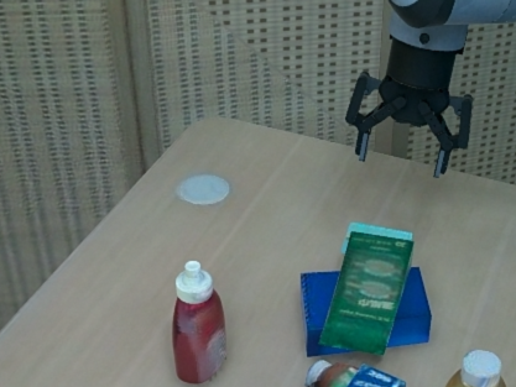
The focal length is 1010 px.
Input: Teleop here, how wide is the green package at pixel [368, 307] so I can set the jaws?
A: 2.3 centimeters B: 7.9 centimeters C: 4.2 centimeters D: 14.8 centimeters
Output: B
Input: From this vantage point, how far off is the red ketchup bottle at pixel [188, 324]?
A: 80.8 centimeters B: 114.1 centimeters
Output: B
